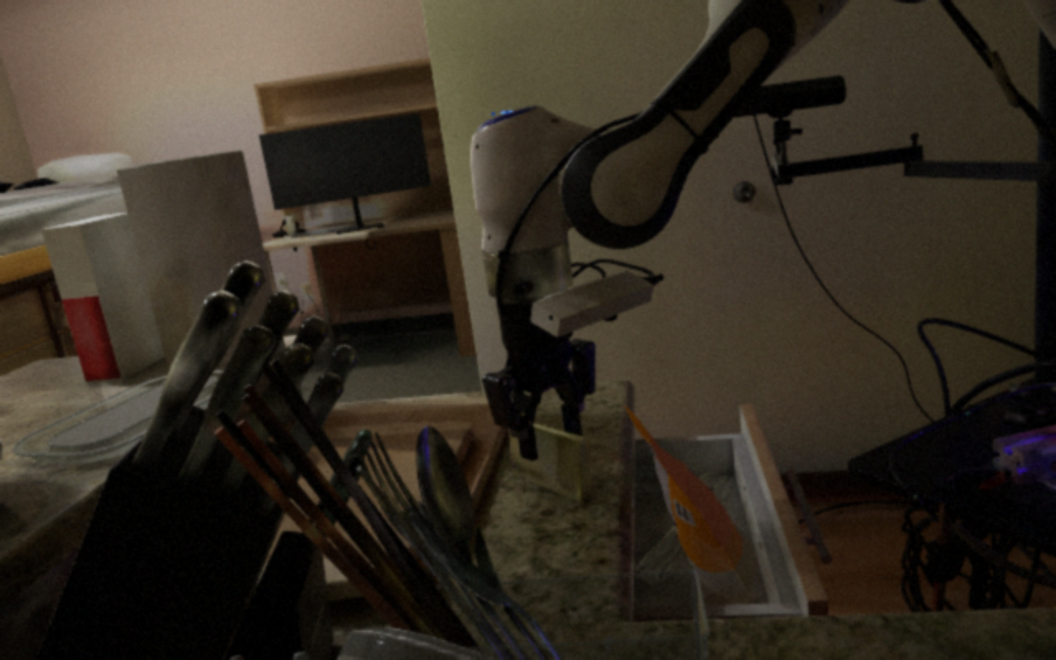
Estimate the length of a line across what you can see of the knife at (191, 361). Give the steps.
Real size: about 12.7 cm
Endpoints: (135, 465), (229, 294)
Size in the image = sqrt((229 - 135)^2 + (465 - 294)^2) = 195 px
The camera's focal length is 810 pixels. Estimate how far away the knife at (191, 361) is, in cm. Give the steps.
Depth = focal length * real size / size in the image = 810 * 12.7 / 195 = 52.8 cm
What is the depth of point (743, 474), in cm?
100.6
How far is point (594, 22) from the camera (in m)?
2.132
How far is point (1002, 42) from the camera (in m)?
2.017
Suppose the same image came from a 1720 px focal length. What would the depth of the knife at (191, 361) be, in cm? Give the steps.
Depth = focal length * real size / size in the image = 1720 * 12.7 / 195 = 112.0 cm
